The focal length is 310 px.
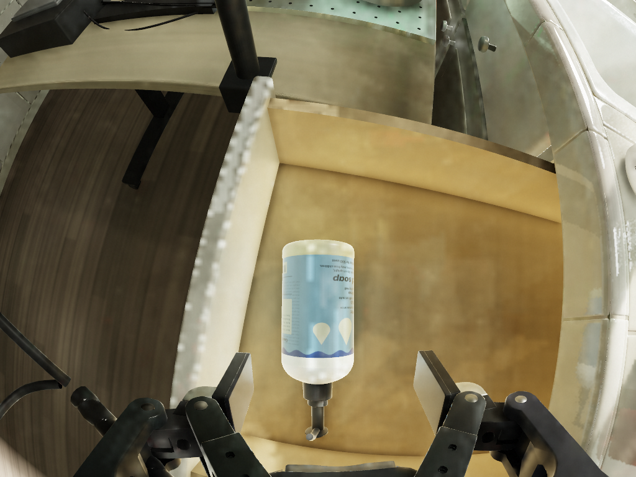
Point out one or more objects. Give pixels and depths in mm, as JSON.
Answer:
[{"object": "hand soap bottle", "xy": [326, 282], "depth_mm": 251}]

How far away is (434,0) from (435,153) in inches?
17.53

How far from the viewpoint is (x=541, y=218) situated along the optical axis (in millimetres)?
336

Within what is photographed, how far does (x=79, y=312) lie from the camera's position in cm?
99.9

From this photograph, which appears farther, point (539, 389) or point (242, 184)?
point (539, 389)

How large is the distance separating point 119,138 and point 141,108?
186 mm

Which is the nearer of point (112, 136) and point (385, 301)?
point (385, 301)

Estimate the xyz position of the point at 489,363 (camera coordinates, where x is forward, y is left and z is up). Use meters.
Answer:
(0.292, -0.197, -0.143)

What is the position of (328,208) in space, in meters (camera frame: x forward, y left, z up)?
(0.336, -0.011, 0.033)

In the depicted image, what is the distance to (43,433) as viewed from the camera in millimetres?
834

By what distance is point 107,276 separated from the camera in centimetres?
104.0

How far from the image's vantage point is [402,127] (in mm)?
245

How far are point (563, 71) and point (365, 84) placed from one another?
0.879 feet

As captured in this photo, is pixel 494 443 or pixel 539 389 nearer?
pixel 494 443

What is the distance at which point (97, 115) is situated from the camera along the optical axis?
49.04 inches

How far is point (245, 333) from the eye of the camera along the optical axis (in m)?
0.30

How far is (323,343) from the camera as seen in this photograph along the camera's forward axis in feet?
0.79

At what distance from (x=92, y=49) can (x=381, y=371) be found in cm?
76.0
